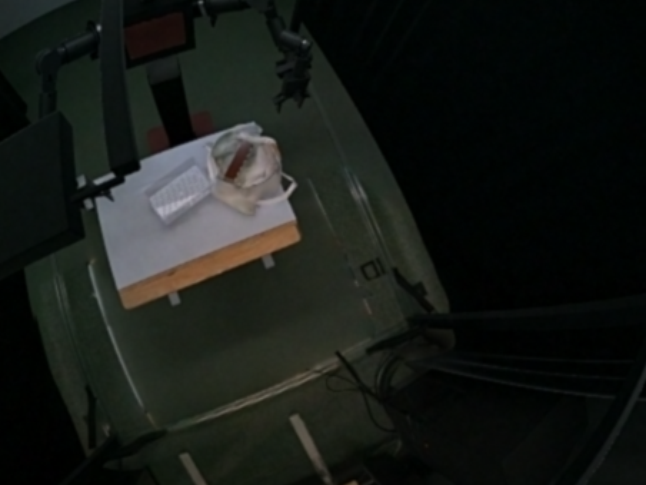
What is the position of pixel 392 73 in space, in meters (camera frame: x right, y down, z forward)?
(0.438, -1.066, 1.723)

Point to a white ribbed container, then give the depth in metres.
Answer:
(179, 185), 1.173 metres

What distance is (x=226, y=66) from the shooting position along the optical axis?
2075mm

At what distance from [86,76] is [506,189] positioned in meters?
3.10

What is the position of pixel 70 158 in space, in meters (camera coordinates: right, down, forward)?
(-0.204, -0.066, 0.185)

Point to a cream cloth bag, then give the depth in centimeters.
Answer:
(250, 182), 119.3 centimeters

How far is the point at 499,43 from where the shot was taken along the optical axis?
101.5cm

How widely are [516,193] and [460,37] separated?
2.654ft

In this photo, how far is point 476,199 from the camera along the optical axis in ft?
5.04

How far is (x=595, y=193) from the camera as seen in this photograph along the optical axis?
877 mm

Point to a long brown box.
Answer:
(242, 155)

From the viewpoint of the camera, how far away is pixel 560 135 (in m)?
0.95

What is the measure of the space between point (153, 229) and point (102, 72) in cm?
105.7

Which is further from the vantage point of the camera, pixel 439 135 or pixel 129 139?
pixel 439 135

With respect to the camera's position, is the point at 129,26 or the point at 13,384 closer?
the point at 129,26

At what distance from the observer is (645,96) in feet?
1.78

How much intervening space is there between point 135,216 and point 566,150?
1.79 metres

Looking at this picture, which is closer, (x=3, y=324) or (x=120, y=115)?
(x=120, y=115)

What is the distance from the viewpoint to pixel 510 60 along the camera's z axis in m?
1.00

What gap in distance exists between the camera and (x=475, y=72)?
1.22 meters
